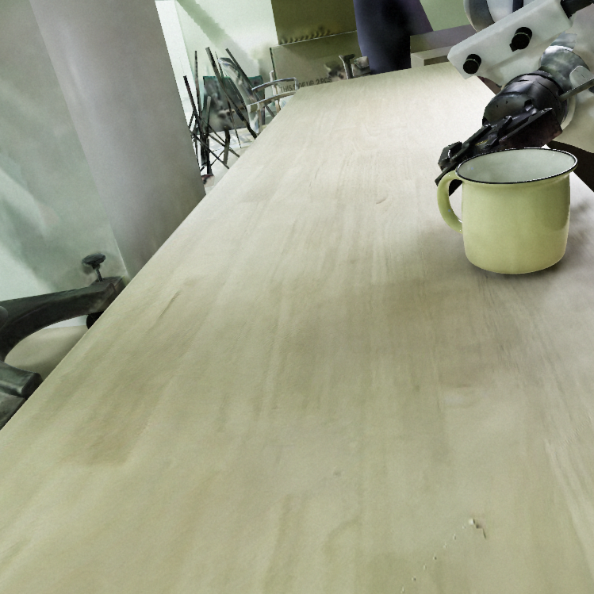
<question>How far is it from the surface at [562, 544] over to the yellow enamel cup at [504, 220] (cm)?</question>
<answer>Around 26.5 centimeters</answer>
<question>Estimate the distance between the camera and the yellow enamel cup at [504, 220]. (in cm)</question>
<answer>Around 44.1 centimeters</answer>
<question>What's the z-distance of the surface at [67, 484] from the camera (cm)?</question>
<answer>Around 34.1 centimeters</answer>
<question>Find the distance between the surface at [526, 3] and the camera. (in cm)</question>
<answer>Around 60.7 centimeters</answer>
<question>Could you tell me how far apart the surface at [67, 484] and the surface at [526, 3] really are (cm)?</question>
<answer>Around 65.6 centimeters</answer>
